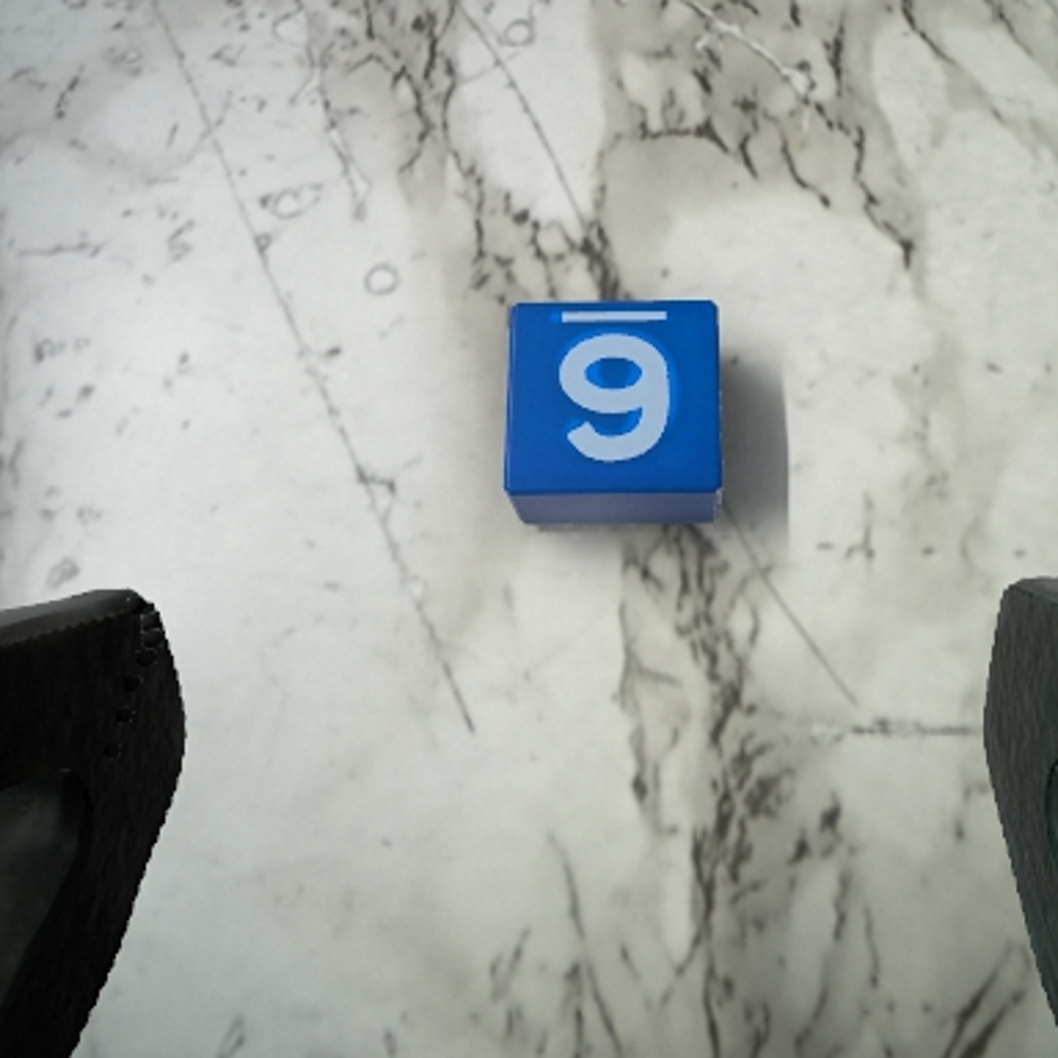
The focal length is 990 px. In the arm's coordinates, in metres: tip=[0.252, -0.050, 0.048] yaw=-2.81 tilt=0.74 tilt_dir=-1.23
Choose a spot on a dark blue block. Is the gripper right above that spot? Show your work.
Dark blue block: at (577, 450)
Where the gripper would land: (635, 740)
Error right in the picture: about -0.007 m
Error up in the picture: about 0.037 m
Picture right, in the arm's axes = (cos(yaw), sin(yaw)) = (cos(-2.81), sin(-2.81)) = (-0.946, -0.326)
Picture up, in the arm's axes = (-sin(yaw), cos(yaw)) = (0.326, -0.946)
Move = error right * picture right + error up * picture up = -0.007 * (-0.946, -0.326) + 0.037 * (0.326, -0.946) = (0.019, -0.033) m
Target = tip + move = (0.252, -0.050) + (0.019, -0.033) = (0.271, -0.083) m
Distance to move = sqrt(0.019^2 + (-0.033)^2) = 0.038 m
Lined up (within 0.02 m)? 0.038 >= 0.02, so no
